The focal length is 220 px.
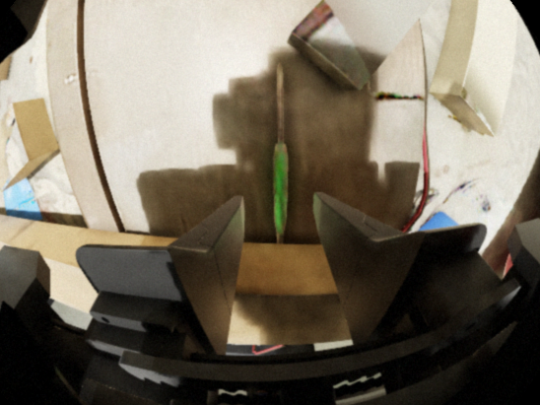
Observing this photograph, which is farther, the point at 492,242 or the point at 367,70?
the point at 492,242

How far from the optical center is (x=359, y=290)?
0.067 metres

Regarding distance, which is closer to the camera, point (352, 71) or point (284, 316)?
point (352, 71)

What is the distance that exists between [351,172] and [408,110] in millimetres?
56

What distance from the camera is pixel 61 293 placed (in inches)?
4.25

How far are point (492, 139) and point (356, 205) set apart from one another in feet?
0.596

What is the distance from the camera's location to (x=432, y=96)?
0.406ft

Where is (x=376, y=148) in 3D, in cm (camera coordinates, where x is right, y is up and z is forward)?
(6.5, 3.3, 12.1)

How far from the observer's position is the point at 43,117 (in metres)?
0.104

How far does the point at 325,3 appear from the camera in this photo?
7.1 centimetres

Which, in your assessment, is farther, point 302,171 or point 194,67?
point 302,171

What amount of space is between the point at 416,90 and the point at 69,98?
0.722ft

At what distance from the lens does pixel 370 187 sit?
0.435 feet

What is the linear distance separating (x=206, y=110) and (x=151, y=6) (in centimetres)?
7.6

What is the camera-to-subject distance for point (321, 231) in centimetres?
9.9

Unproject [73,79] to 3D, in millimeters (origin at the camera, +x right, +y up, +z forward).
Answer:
(-123, 79, 84)

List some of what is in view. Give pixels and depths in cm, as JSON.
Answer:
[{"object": "brown wooden board", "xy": [78, 116], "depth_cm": 9.6}, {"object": "short wooden block", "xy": [33, 132], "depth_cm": 9.3}, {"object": "pale rectangular block", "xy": [467, 79], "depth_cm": 8.6}, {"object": "grey rectangular block", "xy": [353, 53], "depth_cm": 8.2}]

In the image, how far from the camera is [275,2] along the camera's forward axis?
83 mm
